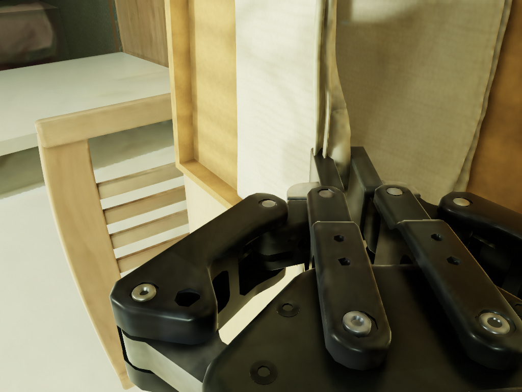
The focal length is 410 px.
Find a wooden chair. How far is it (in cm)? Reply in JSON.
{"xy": [66, 167], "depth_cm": 56.4}
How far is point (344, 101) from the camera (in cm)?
16.1
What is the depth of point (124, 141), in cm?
168.7
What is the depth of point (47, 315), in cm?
92.2
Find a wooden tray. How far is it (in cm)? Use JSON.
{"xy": [182, 84], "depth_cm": 36.6}
